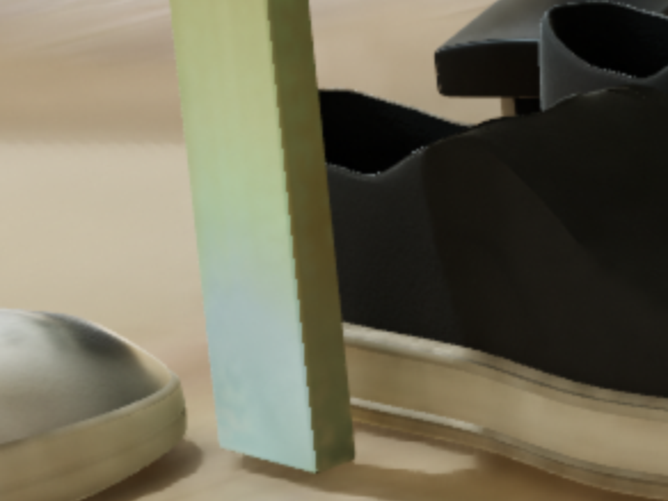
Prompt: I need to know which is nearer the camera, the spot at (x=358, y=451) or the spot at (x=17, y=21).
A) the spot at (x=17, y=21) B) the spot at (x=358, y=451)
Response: B

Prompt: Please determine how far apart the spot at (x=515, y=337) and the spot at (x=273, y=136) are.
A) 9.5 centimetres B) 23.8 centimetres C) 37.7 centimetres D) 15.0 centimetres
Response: A

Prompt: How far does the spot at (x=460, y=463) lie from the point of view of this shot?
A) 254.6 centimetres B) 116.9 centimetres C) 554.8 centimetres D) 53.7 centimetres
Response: B

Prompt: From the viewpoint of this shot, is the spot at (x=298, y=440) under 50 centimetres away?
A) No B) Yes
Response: A

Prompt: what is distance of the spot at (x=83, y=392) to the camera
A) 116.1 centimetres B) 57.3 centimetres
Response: A

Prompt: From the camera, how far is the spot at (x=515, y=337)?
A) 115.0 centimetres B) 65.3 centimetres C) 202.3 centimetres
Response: A

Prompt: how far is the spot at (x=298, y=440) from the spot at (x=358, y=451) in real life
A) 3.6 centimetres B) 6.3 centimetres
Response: A

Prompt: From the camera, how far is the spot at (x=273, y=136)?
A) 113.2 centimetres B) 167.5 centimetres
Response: A

